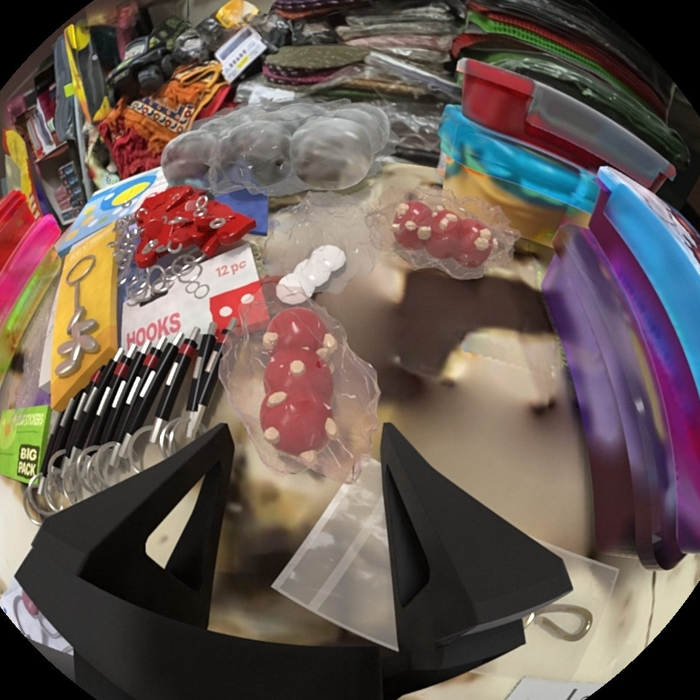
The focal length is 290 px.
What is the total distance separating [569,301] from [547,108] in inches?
4.51

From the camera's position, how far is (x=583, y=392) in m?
0.123

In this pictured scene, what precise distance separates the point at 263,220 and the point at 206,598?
0.222 meters

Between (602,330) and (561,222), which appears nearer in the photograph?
(602,330)

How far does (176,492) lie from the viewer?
62mm

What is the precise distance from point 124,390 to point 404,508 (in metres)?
0.135

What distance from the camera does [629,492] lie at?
2.95 inches

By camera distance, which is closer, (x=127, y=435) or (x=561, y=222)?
(x=127, y=435)

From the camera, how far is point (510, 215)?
0.602 feet

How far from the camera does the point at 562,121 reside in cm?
10.2

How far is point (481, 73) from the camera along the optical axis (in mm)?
105

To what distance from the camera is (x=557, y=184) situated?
0.139 meters

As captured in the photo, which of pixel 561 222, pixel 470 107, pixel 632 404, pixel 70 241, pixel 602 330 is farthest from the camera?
pixel 70 241

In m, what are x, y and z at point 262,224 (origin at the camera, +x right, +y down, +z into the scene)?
(-0.063, -0.090, 0.193)

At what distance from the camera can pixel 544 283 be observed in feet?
0.536

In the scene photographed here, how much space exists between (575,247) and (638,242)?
0.151 feet

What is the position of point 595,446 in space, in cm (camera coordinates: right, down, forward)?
(12.4, 4.8, 10.6)
